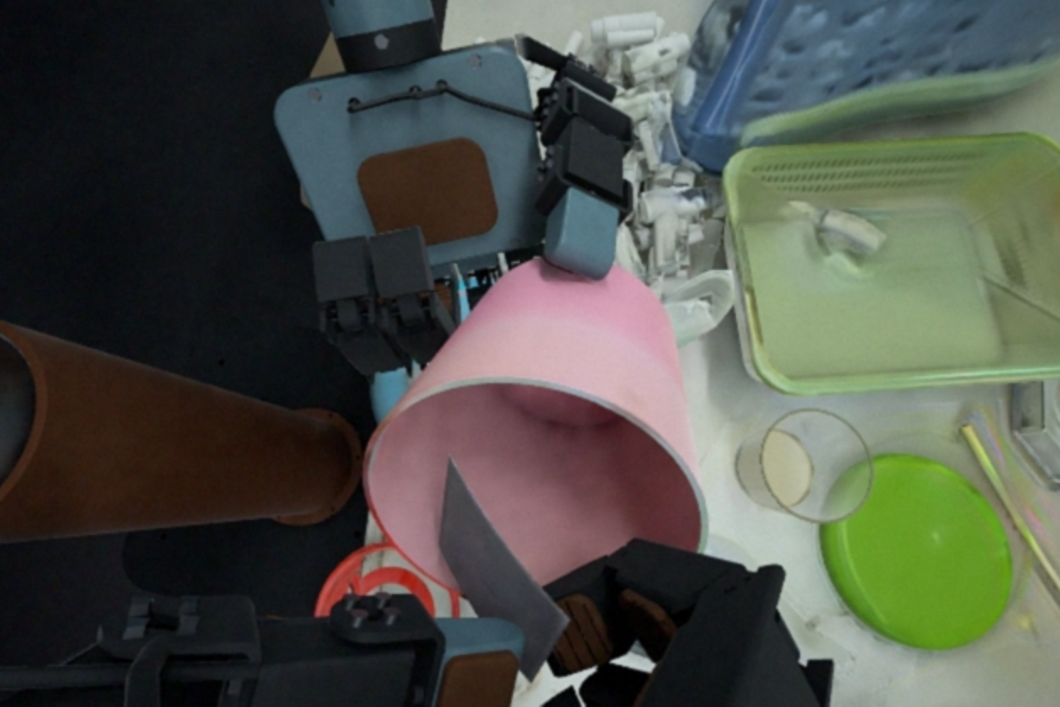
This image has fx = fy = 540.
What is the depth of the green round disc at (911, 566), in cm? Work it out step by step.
Physical size ≈ 14.5 cm
Edges: (866, 625), (975, 485)
Apparent size = √((975 - 866)² + (625 - 485)²) = 177 px
Depth = focal length × physical size / apparent size = 540 × 14.5 / 177 = 44.2 cm
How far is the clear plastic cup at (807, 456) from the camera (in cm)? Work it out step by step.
Physical size ≈ 8.1 cm
Edges: (789, 514), (823, 410)
Apparent size = √((823 - 789)² + (514 - 410)²) = 109 px
Depth = focal length × physical size / apparent size = 540 × 8.1 / 109 = 40.1 cm
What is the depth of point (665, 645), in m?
0.109
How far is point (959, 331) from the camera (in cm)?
49.7
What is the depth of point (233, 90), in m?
1.445
